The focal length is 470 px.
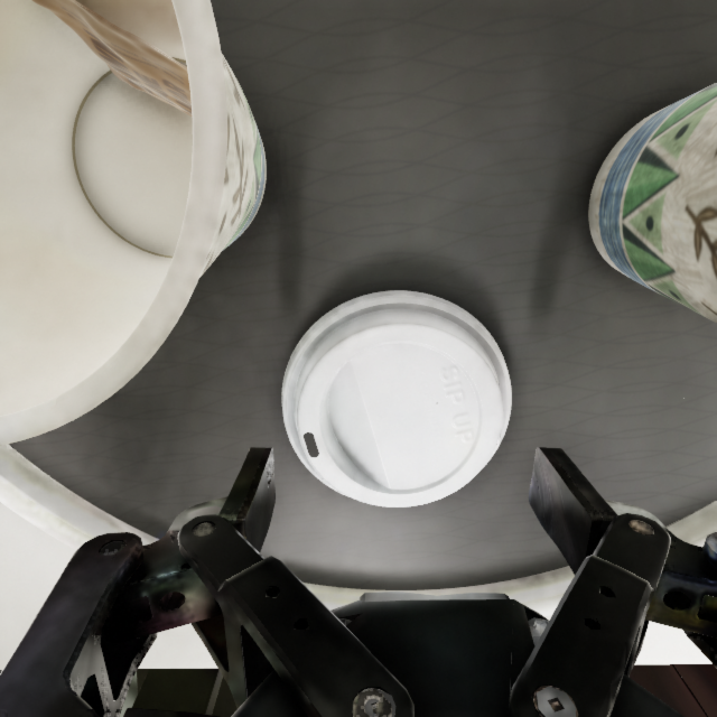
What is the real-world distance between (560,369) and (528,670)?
5.21 inches

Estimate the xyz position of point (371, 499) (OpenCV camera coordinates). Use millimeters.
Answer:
(5, 55, 184)

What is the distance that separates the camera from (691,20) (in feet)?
0.48

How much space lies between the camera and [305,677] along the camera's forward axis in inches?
2.76

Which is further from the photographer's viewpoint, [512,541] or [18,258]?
[512,541]

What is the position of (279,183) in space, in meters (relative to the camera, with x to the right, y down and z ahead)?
(-0.027, -0.061, 0.162)

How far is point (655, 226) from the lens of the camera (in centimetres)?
11.9

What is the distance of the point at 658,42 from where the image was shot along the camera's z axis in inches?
5.86

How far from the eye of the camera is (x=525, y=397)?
7.41 inches

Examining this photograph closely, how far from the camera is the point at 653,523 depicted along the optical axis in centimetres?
11.0

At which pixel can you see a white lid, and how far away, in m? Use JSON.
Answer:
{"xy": [408, 437], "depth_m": 0.176}

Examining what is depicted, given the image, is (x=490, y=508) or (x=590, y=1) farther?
(x=490, y=508)

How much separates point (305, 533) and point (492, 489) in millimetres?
85

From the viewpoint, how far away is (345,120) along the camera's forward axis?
0.510ft

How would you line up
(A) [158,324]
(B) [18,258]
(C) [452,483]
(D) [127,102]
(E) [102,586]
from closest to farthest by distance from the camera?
1. (A) [158,324]
2. (E) [102,586]
3. (B) [18,258]
4. (D) [127,102]
5. (C) [452,483]

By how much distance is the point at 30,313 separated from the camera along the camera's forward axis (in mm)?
103

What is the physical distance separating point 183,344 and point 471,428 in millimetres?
114

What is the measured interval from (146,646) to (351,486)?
0.294 ft
